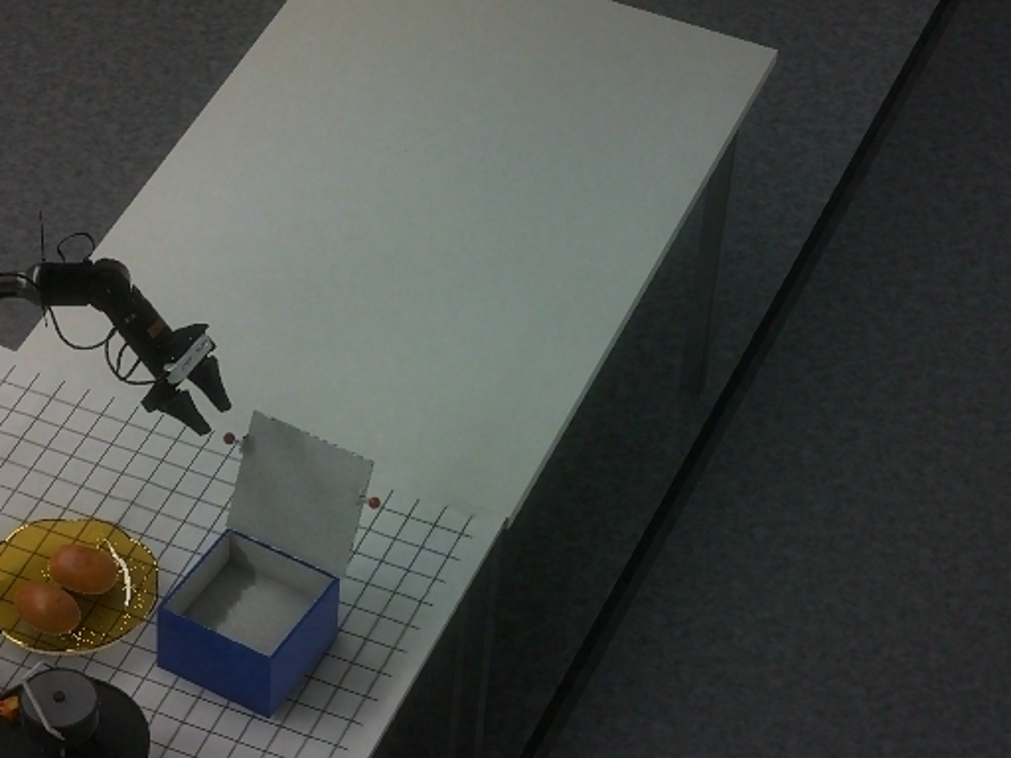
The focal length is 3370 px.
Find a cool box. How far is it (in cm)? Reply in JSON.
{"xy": [281, 608], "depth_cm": 451.9}
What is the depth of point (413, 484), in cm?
479.0
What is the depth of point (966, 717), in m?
5.543
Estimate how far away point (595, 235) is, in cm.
521.1
